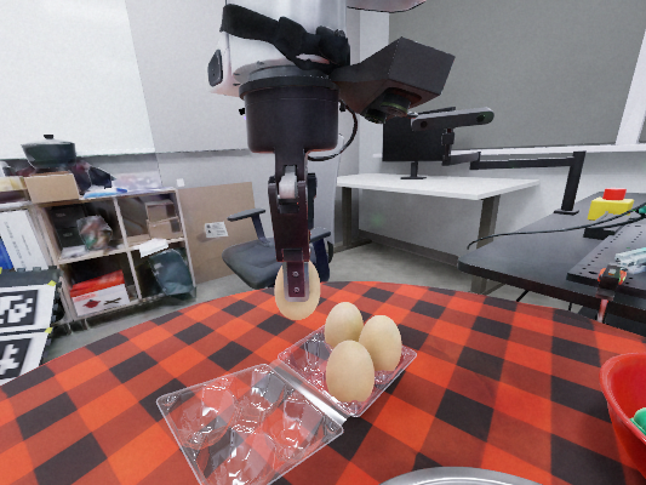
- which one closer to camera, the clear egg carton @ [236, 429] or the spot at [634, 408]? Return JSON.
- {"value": "clear egg carton @ [236, 429]"}
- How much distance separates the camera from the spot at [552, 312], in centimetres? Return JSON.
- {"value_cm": 42.5}
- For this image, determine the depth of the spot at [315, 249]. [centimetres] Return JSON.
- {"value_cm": 111.5}
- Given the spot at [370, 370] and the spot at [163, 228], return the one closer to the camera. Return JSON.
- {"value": "spot at [370, 370]"}
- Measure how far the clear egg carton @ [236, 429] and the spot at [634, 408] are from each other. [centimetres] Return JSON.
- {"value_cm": 32.4}
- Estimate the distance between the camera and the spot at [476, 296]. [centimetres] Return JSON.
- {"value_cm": 47.1}
